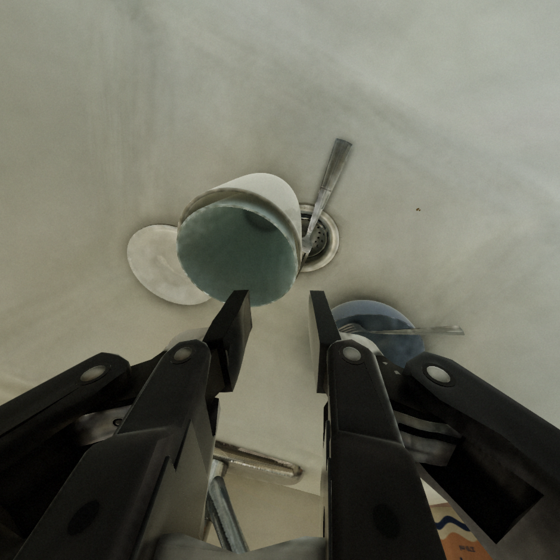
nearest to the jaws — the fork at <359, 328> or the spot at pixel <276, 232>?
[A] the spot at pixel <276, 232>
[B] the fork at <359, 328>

[A]

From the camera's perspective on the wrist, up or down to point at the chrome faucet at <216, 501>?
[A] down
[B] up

[A]

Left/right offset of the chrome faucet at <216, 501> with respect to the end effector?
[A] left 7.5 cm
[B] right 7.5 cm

[A]

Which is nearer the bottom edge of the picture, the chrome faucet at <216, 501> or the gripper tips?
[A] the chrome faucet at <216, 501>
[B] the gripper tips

[A]

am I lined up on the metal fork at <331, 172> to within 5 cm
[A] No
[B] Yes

[A]

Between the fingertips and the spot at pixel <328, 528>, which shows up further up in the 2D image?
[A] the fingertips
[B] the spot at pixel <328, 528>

[A]

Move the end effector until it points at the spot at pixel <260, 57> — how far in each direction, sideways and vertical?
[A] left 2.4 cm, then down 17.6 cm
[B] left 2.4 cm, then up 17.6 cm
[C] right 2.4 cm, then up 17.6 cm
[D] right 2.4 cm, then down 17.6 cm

[B]

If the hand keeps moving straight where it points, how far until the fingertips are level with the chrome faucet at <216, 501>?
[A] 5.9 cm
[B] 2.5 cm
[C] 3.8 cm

[B]

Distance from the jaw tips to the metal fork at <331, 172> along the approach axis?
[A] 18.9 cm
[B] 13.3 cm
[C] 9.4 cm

[A]

